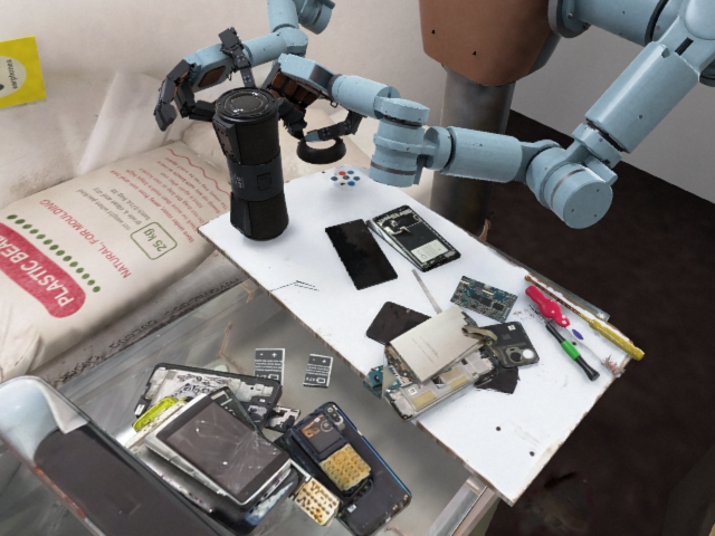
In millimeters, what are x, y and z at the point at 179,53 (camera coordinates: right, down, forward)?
(-525, -635, 1803)

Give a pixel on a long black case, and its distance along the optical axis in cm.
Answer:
[89,451], 67.7 cm

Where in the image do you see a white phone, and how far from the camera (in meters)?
(210, 461), 0.688 meters

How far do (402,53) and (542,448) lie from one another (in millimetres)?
2174

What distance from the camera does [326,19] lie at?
1.43 m

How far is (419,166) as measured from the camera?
82.4 cm

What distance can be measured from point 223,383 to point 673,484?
5.535 feet

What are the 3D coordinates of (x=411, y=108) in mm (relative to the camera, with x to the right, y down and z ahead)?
(69, -201, 759)

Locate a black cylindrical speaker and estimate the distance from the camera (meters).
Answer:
[260, 185], 0.911 meters

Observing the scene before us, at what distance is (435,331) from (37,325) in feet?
3.01

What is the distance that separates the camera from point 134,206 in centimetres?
157.6

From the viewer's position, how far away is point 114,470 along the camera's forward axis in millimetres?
662

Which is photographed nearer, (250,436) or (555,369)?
(250,436)

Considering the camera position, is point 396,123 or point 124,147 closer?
point 396,123

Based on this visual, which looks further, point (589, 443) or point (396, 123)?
point (589, 443)

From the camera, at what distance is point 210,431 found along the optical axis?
714 mm

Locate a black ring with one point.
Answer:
(302, 153)

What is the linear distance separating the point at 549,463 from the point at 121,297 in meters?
1.40

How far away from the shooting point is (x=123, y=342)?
5.261 feet

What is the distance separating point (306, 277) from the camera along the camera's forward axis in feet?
3.13

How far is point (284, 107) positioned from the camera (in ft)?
3.05
